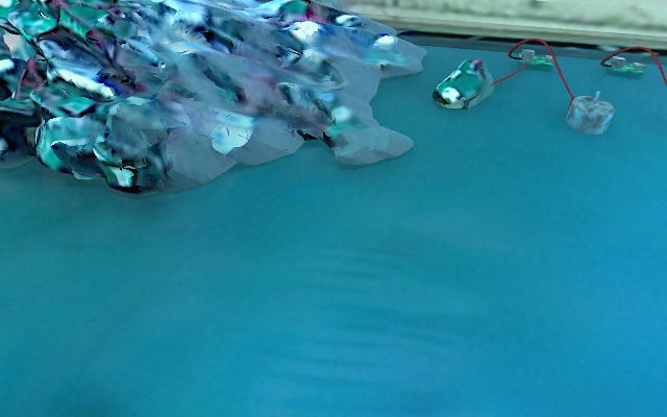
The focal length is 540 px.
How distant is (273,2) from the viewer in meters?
0.355

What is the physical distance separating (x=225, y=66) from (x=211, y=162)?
0.053 m

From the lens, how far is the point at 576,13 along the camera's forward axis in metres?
0.413

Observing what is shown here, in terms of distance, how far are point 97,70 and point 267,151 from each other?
0.100 m

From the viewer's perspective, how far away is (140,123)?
25.2 cm

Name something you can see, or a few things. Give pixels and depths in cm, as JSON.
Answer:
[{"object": "silver motor", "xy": [578, 114], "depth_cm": 31.2}, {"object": "electronic component", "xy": [465, 87], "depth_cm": 33.0}]

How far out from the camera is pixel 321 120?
29.9 cm

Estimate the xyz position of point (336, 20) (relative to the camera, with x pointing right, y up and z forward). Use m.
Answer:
(0.002, 0.129, 0.372)

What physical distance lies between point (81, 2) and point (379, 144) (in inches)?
6.81

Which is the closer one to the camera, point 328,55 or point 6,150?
point 6,150

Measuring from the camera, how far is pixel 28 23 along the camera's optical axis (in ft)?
0.936

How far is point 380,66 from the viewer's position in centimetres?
34.8

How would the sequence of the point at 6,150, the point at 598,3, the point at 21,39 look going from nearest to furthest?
the point at 6,150 < the point at 21,39 < the point at 598,3

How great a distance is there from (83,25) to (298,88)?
115 millimetres

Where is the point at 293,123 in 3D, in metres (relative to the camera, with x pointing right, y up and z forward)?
(-0.022, 0.046, 0.291)

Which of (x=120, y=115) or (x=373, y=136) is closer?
(x=120, y=115)

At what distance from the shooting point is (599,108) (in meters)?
0.313

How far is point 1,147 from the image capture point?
268 mm
